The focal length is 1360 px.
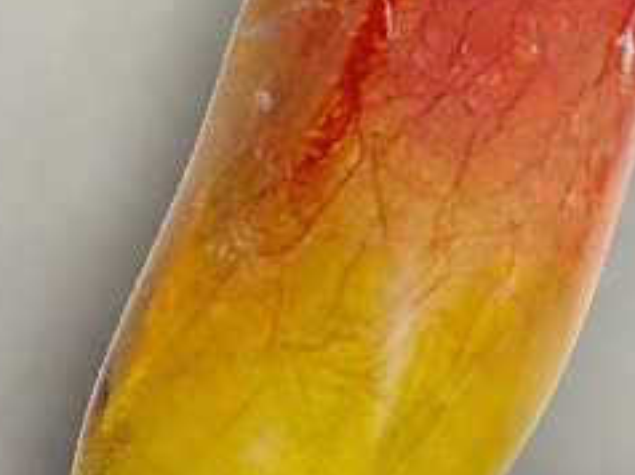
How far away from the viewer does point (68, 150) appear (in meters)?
0.16

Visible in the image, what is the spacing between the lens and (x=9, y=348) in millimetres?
151

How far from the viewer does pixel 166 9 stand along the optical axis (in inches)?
6.64

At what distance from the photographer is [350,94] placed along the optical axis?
12.4cm

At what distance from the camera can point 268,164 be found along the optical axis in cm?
12.3

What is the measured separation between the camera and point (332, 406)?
0.11 m

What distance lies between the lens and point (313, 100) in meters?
0.12

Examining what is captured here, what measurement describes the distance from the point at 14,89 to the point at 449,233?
66 millimetres

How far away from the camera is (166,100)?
0.17 meters

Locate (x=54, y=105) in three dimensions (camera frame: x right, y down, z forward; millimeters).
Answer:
(-31, -16, 161)

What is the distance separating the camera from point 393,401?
11.4cm

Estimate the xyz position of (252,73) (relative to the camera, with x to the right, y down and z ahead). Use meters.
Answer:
(-0.006, -0.016, 0.133)

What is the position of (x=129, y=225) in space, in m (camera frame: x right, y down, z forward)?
(-0.022, -0.001, 0.159)
